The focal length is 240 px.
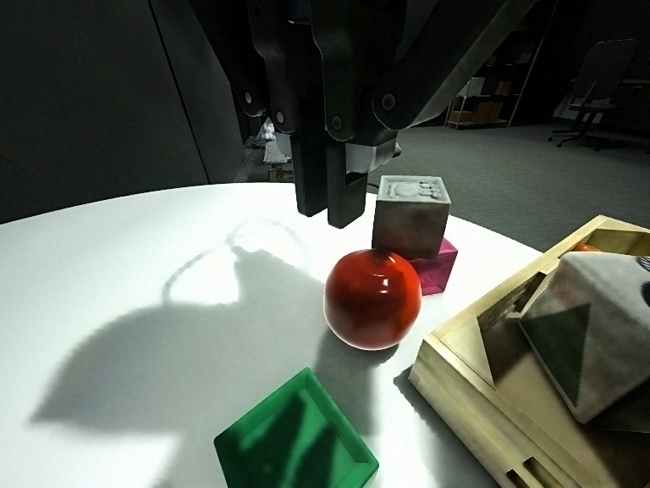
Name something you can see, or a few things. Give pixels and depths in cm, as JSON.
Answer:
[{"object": "round red fruit", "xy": [385, 303], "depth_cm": 15.6}, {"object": "gray block", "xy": [409, 210], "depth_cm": 18.9}]

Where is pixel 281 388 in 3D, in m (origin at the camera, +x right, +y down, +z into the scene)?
(-0.023, 0.076, 0.126)

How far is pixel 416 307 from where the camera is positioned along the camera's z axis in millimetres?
167

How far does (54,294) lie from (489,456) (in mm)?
412

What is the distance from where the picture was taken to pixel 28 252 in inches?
12.91

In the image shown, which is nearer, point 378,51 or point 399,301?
point 378,51

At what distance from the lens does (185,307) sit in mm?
241

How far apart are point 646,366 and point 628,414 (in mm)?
38

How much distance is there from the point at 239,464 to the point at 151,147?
1.42 meters

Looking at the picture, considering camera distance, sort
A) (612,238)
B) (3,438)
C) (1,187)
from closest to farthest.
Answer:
(3,438) < (612,238) < (1,187)

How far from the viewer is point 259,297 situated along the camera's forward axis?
25.0 centimetres

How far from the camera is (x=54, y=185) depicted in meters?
0.67

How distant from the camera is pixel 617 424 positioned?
0.14 meters

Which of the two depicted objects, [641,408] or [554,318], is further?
[554,318]

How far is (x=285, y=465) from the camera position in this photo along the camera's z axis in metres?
0.10

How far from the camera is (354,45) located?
65 mm

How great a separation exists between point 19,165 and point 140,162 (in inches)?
19.70

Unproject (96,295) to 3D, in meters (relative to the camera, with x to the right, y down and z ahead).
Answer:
(-0.247, 0.055, 0.259)
